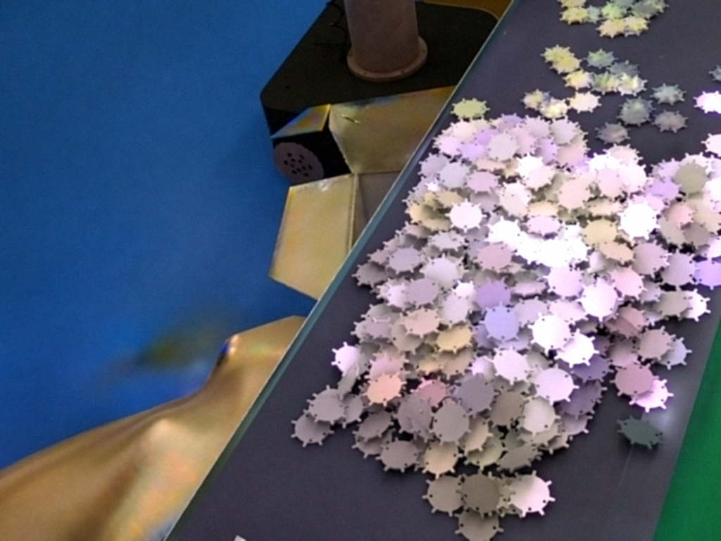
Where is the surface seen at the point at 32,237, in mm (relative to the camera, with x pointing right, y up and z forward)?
(-826, 84, 2273)

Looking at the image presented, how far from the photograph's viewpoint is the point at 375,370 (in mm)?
876

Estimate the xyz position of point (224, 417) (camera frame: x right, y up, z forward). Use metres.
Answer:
(-0.228, -0.247, 1.517)

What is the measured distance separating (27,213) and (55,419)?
688mm

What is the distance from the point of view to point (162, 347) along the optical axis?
196.7 cm

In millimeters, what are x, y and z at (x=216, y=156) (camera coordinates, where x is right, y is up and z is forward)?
(-380, 300, 2384)

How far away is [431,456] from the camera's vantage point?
83.1 centimetres

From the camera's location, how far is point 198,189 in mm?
2306

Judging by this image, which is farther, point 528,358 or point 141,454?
point 141,454

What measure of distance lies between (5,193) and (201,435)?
48.51 inches

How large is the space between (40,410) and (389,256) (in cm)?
120.3

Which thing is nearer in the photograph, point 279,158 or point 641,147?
point 641,147

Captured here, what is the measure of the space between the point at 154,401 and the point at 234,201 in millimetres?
598

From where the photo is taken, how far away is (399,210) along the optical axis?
106.5 centimetres

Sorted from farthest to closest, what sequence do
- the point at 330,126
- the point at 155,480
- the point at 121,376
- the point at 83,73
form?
the point at 83,73 > the point at 121,376 > the point at 330,126 > the point at 155,480

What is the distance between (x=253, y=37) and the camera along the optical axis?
274.6cm

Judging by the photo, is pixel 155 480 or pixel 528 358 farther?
pixel 155 480

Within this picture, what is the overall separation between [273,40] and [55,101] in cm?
67.1

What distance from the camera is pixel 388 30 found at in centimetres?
200.7

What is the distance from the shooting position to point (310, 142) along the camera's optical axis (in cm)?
210.9

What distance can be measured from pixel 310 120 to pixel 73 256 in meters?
0.84

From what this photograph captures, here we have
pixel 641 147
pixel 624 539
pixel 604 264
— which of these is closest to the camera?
pixel 624 539

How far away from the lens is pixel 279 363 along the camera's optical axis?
938mm
